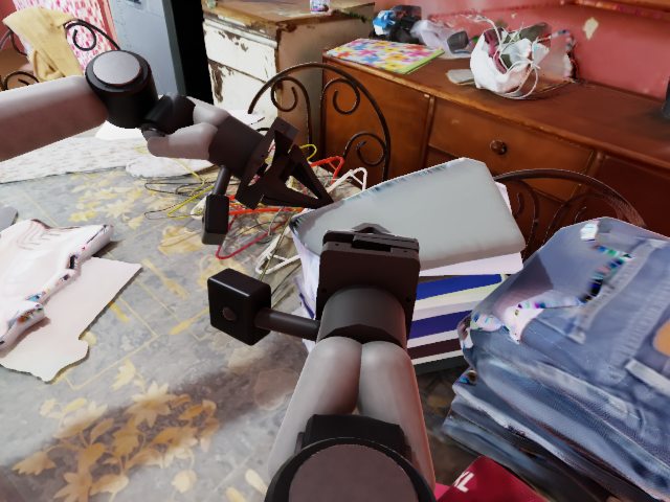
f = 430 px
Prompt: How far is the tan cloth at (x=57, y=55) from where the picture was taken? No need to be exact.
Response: Approx. 147cm

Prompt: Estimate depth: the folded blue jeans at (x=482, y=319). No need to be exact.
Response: Approx. 45cm

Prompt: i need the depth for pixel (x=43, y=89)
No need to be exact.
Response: Approx. 42cm

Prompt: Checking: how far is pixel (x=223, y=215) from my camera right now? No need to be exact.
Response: Approx. 43cm

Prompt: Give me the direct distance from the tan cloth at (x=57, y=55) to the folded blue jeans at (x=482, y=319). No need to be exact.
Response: Approx. 167cm

